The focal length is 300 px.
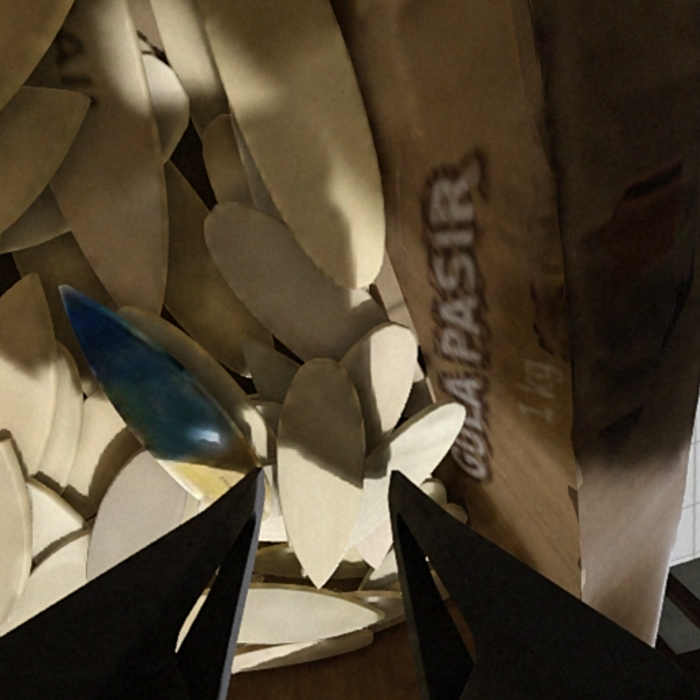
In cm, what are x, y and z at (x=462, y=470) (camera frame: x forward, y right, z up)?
(14.5, 5.4, -6.0)

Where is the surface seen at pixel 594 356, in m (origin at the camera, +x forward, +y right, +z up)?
(0.087, 0.066, -0.003)

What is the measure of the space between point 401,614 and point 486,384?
0.510 feet

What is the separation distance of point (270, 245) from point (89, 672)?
9.5 centimetres

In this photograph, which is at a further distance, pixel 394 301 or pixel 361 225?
pixel 394 301

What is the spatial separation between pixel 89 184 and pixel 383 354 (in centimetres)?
9.6

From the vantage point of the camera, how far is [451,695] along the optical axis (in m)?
0.07

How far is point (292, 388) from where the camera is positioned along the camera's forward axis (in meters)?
0.10

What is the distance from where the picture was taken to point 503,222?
8.1cm

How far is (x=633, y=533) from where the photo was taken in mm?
120

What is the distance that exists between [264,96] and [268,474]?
120 millimetres

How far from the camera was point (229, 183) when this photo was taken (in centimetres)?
9.5

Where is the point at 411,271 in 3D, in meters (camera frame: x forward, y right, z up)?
(0.111, 0.021, 0.026)

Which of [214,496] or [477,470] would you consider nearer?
[214,496]

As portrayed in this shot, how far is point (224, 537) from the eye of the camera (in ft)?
0.21

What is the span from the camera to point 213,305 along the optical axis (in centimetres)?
10.9

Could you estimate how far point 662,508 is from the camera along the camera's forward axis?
5.10 inches

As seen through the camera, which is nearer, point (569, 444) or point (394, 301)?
point (569, 444)

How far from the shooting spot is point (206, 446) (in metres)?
0.10

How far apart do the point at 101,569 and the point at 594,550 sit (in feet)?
0.65
